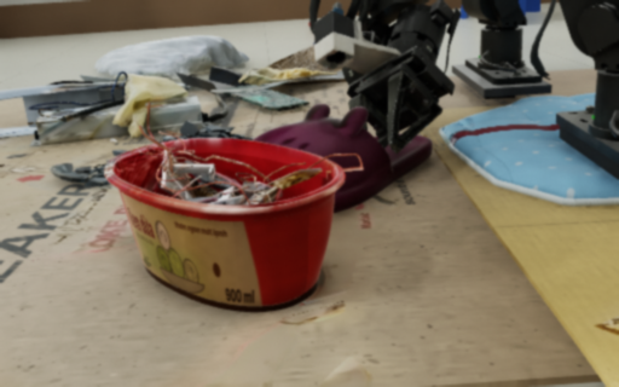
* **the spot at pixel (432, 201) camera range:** 631 mm
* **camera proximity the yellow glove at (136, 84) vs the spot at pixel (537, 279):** the spot at pixel (537, 279)
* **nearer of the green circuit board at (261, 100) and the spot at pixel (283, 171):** the spot at pixel (283, 171)
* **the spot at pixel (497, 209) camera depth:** 591 mm
